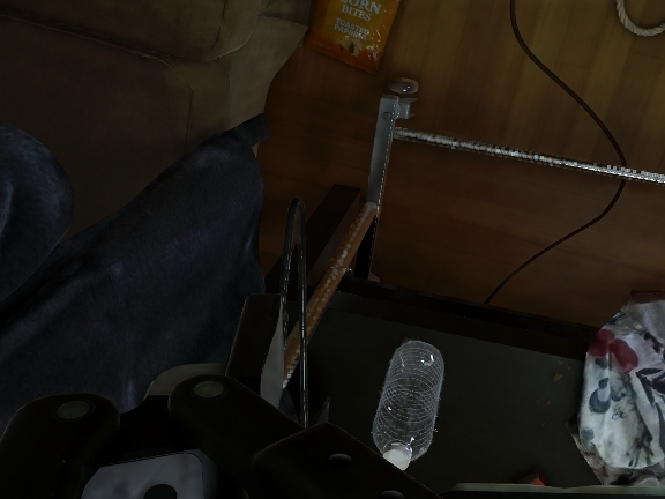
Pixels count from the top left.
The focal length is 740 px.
- Judging from the image, how far is the water bottle at (x=405, y=390) from the hanger at (x=297, y=231)? Give it in centimetres. Digits only.
= 24.2
- hey which is further back, the clothes rack at (x=358, y=231) or the water bottle at (x=405, y=390)
= clothes rack
- Which has the larger distance to the camera, the hanger at (x=297, y=231) or the twisted cord at (x=620, y=9)?
= twisted cord
- Please tell me the depth of the spot at (x=547, y=21) as seen from the camera. Give it in centimetres. Digits only.
= 115.0
- Of the spot at (x=490, y=357) and the spot at (x=525, y=96), which is a longer way from the camera?
= spot at (x=525, y=96)
- The spot at (x=420, y=312) — depth? Give it in centimetres. Digits only.
= 93.1
- As seen in the photo, which lies farther from the camera: the spot at (x=74, y=64) or the spot at (x=654, y=134)?
= spot at (x=654, y=134)
